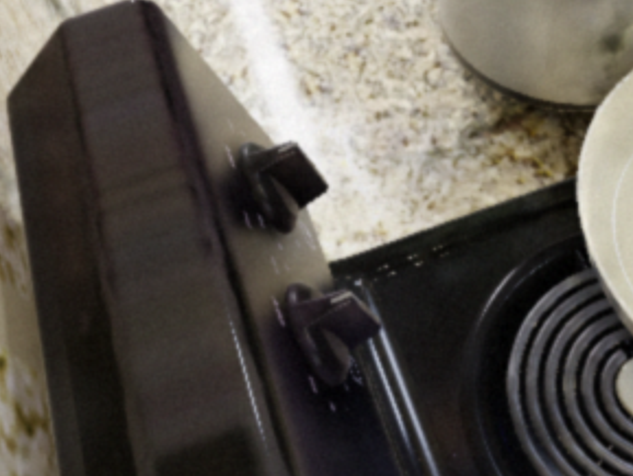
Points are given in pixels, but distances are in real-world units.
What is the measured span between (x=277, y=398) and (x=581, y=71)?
0.445 meters

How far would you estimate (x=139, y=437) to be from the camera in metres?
0.237

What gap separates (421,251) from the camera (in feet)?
1.844

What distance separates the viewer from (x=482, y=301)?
54.3cm

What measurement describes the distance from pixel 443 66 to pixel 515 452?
1.167 feet

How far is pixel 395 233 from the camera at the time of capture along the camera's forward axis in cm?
63.8

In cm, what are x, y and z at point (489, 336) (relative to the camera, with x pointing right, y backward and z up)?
(11.7, -53.0, -6.7)

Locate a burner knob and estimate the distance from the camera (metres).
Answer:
[283, 178], 0.340 metres

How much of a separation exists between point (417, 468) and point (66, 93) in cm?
31.7

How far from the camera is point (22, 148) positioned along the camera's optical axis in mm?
325

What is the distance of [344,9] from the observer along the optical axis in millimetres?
758

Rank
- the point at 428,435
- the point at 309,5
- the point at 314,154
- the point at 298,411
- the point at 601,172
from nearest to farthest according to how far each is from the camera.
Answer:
the point at 298,411
the point at 428,435
the point at 601,172
the point at 314,154
the point at 309,5

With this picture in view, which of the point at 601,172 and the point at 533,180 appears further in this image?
the point at 533,180

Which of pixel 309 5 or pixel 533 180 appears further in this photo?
pixel 309 5

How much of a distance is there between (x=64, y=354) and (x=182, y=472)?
0.072 meters

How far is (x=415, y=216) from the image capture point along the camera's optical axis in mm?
642

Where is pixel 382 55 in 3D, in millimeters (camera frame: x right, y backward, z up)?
(61, -725, 167)

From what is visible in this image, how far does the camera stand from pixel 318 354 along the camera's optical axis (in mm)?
294
